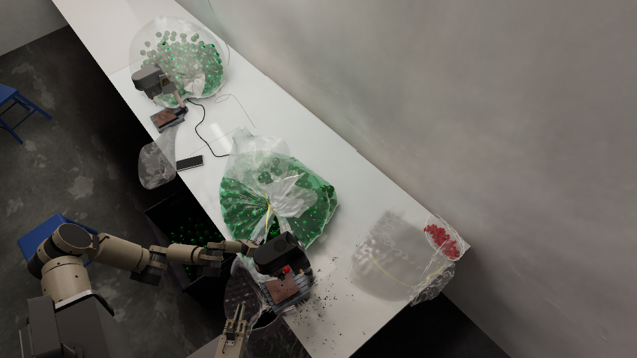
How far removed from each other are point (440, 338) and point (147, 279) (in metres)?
1.513

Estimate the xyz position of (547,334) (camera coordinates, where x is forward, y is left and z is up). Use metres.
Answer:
(1.518, -0.927, -0.631)

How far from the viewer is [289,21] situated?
1.759 metres

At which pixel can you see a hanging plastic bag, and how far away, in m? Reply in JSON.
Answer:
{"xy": [149, 160], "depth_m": 2.056}

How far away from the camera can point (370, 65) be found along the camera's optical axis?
144.0 cm

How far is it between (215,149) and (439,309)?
153.8 centimetres

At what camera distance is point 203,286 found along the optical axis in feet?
6.759

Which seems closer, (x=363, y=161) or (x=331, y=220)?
(x=331, y=220)

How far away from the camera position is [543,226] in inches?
46.64

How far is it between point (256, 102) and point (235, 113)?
14.8 centimetres

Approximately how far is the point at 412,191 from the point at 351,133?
431 millimetres

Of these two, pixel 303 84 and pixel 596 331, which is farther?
pixel 303 84

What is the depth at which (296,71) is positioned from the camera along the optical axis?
6.630 ft

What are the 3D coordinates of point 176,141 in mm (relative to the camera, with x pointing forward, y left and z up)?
(2168, 819, 214)

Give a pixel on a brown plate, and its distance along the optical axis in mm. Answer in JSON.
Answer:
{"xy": [288, 290], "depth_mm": 1536}

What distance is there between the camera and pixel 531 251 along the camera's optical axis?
4.276 feet

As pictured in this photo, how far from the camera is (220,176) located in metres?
1.977

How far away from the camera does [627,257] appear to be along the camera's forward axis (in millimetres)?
997

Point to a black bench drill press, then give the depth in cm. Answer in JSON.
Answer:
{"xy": [282, 255], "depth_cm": 129.1}

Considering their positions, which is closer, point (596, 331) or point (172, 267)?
point (596, 331)
